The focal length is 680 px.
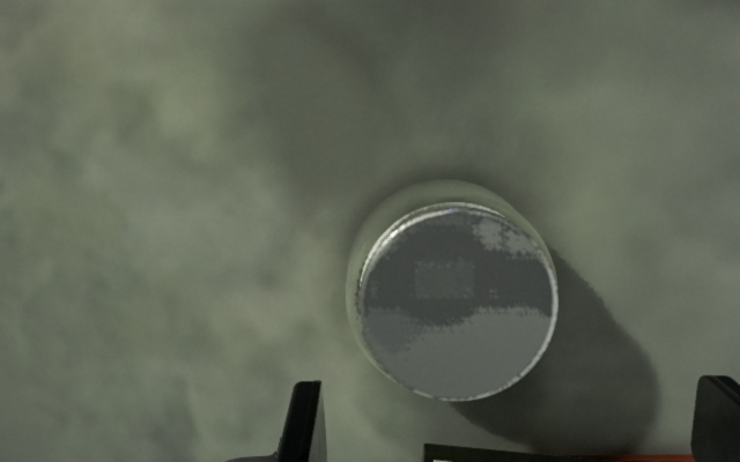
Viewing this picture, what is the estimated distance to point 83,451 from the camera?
0.958 feet

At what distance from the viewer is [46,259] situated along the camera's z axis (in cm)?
27.2

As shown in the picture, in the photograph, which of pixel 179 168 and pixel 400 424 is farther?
pixel 400 424

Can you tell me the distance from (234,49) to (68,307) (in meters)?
0.126

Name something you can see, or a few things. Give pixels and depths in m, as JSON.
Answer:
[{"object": "silver disc", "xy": [486, 332], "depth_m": 0.213}]

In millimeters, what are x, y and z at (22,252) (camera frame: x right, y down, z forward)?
(-140, 9, 271)

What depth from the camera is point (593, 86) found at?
0.842 feet

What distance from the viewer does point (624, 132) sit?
0.261 m

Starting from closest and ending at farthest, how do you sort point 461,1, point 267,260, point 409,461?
point 461,1
point 267,260
point 409,461

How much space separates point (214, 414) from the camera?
28.8 centimetres

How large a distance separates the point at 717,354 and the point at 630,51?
5.17 inches

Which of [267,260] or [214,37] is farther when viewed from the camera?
[267,260]

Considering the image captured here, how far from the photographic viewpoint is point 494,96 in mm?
258

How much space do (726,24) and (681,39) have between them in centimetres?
1.7

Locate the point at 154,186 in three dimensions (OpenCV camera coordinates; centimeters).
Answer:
(-8.5, -1.7, 26.5)

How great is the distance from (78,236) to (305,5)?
0.128 metres

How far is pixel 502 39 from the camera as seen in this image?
0.253 metres

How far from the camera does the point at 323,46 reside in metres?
0.253
